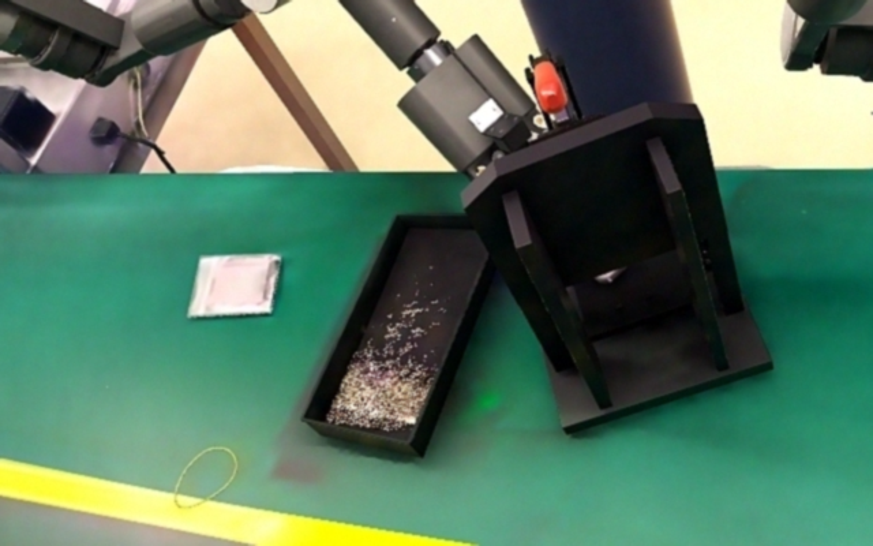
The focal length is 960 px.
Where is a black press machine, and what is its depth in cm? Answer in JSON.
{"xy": [633, 174], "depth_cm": 63.0}
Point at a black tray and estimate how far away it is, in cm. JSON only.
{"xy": [446, 232], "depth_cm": 96.5}
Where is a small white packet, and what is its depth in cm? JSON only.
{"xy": [225, 292], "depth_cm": 102.6}
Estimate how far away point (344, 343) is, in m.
0.905
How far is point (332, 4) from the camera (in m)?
2.609
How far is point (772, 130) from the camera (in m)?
1.841
